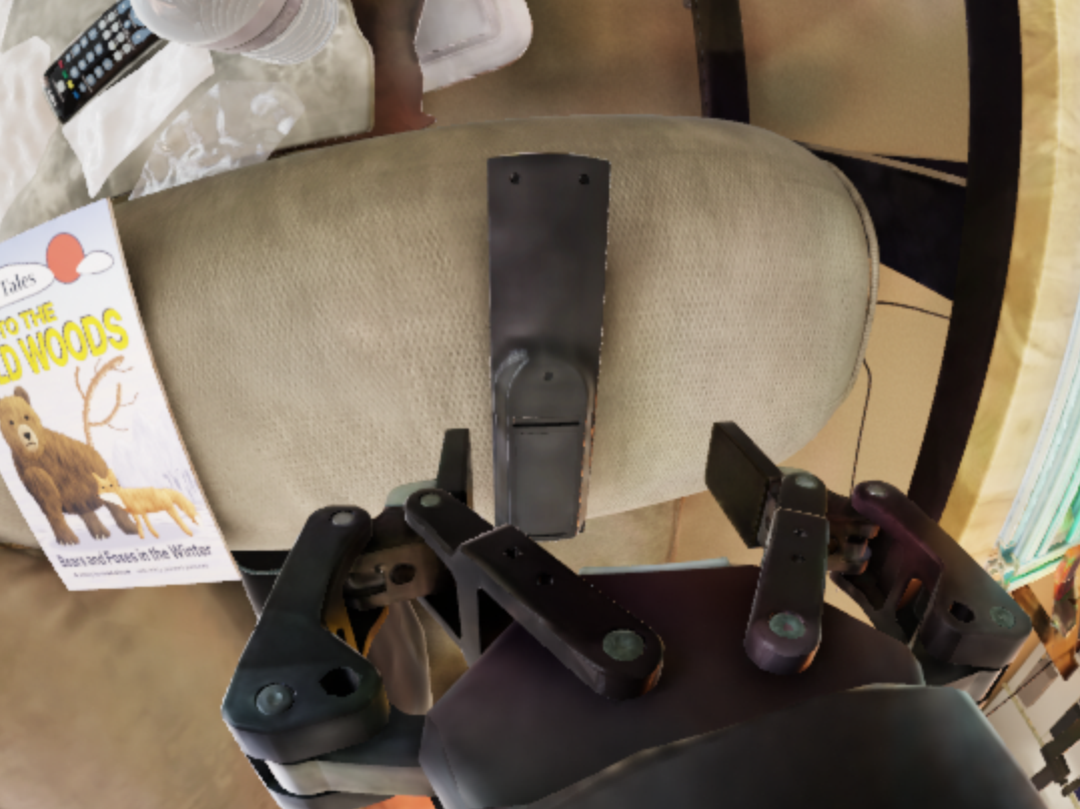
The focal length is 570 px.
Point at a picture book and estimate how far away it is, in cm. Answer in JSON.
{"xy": [55, 417], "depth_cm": 24.0}
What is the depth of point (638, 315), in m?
0.25
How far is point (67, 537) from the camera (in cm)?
28.0
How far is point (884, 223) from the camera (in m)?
0.40
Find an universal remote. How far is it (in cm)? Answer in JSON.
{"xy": [111, 37], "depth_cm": 22.7}
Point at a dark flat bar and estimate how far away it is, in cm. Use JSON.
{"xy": [546, 281], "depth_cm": 22.5}
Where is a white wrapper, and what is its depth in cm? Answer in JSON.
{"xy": [153, 99], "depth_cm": 26.4}
